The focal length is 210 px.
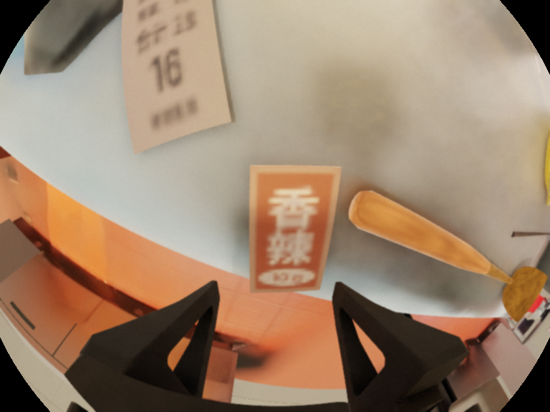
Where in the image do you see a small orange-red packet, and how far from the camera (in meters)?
(276, 209), 0.114 meters

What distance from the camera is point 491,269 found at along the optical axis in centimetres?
12.0

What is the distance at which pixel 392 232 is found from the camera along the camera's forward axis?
3.78 inches

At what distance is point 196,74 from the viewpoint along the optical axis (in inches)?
3.44

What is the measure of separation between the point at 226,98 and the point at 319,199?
7.1 centimetres

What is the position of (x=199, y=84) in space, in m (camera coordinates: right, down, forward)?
(-0.038, -0.062, 0.089)

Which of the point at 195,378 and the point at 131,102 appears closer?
the point at 195,378

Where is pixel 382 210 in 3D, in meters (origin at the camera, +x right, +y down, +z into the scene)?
(0.052, 0.002, 0.092)

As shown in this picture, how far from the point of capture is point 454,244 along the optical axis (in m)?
0.10

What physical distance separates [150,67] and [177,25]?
0.093 feet

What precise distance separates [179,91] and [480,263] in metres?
0.25

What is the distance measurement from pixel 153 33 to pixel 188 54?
0.03m

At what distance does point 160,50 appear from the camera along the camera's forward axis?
0.08 m

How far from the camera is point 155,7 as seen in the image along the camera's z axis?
0.227ft

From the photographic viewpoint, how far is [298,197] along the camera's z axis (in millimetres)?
112

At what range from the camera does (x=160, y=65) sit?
84mm

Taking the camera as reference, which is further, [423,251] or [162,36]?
[423,251]

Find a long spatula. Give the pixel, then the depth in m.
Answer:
(383, 221), 0.093 m

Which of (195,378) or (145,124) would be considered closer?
(195,378)
